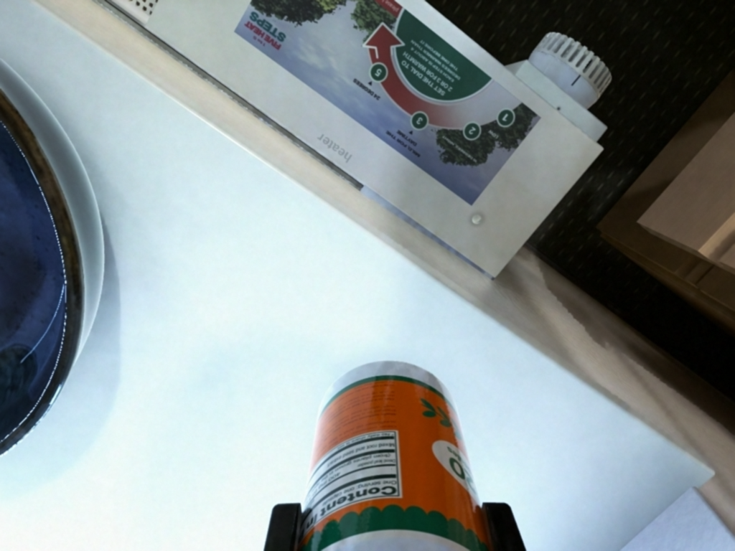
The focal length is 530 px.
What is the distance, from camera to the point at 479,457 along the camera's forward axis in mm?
260

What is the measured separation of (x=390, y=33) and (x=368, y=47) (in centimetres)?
1.7

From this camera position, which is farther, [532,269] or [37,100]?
[532,269]

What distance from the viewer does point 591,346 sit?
1.476ft

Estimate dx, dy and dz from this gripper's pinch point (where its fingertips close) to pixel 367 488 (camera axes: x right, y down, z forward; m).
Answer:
(-0.006, -0.016, -0.018)

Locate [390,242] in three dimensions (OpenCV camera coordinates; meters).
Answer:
(0.010, -0.015, 0.233)

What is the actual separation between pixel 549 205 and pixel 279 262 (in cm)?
23.7

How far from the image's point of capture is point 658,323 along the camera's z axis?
3.574 feet

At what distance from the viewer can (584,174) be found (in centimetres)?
97.7

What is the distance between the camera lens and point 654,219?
0.444m

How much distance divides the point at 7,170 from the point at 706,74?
1.071 metres

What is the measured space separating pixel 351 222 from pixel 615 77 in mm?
890

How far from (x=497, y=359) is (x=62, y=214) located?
18.2 cm

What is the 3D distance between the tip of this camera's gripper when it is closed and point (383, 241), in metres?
0.115

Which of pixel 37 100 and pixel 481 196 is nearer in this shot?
pixel 37 100

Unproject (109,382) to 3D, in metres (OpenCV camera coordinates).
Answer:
(-0.121, 0.050, 0.247)

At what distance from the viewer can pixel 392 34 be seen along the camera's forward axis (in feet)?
1.139

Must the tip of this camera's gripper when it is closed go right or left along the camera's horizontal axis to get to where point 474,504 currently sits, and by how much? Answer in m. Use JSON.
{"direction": "right", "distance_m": 0.021}

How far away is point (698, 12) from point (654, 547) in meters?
0.949

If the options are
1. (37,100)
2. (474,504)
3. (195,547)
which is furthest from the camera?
(195,547)

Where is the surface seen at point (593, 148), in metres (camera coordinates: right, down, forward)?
(0.159, -0.090, 0.371)

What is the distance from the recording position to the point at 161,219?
22.1 centimetres

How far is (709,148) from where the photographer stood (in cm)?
43.5

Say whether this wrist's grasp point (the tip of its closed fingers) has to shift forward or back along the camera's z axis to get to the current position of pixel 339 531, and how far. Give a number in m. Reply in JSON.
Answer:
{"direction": "back", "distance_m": 0.027}

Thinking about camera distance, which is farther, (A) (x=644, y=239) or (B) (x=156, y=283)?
(A) (x=644, y=239)

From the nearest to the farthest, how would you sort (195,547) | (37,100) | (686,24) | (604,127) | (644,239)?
(37,100) → (195,547) → (604,127) → (644,239) → (686,24)

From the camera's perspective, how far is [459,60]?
1.155 ft
